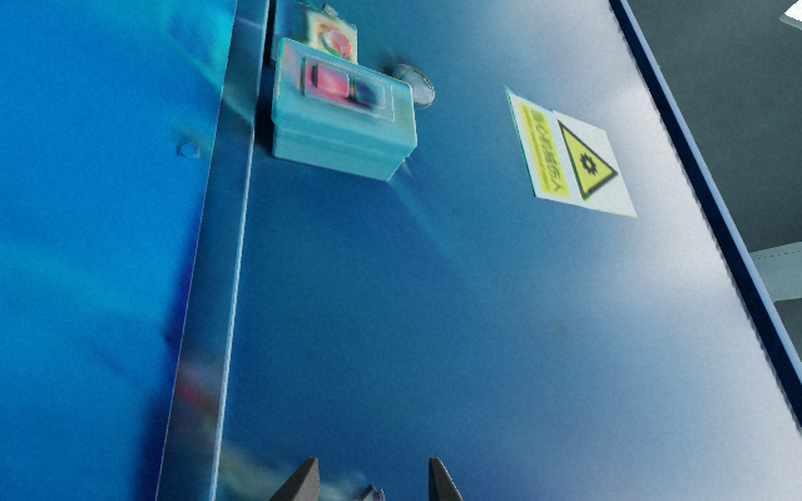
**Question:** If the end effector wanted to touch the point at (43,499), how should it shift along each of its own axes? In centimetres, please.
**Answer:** 12.2 to the left; 2.2 down; 0.9 forward

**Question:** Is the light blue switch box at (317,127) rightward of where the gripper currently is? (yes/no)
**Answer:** no

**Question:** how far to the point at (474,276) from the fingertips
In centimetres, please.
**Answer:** 18.5

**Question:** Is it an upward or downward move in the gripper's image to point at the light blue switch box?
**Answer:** up

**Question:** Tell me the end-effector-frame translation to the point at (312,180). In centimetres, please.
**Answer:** 5.8 to the left; 9.6 up; 14.9 forward

